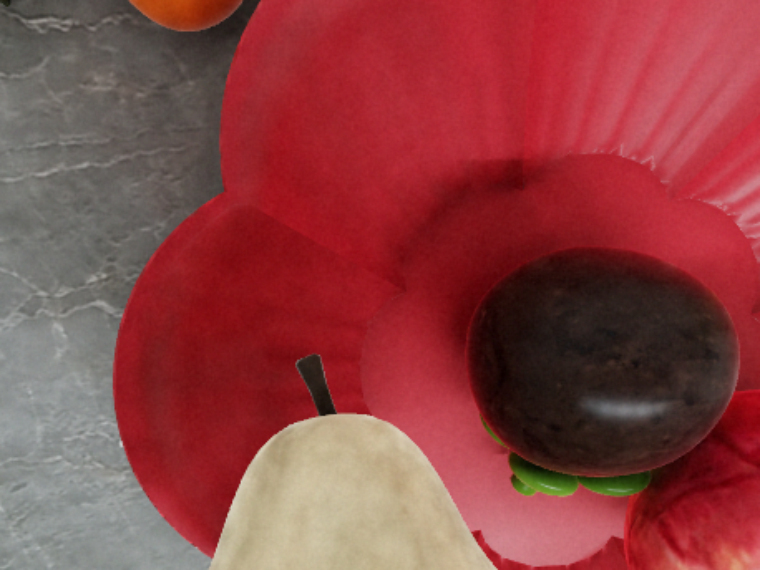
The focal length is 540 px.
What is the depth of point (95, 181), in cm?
16.4
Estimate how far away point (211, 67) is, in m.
0.159
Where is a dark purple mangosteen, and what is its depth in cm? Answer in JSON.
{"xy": [603, 323], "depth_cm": 11.3}
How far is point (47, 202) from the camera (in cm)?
16.4
